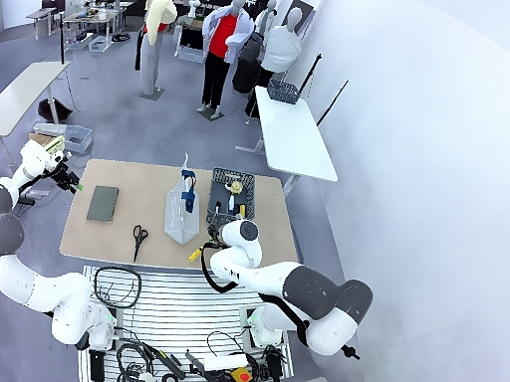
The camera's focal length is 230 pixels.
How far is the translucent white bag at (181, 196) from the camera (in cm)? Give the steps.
True size ~ 34.1 cm
Endpoints: (181, 168), (181, 244)
Size in pixels = 244 - 168 = 76 px
Depth = focal length * true size / size in pixels = 230 * 34.1 / 76 = 103.2 cm
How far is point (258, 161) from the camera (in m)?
2.87
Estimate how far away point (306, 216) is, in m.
2.59
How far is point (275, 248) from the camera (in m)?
1.20
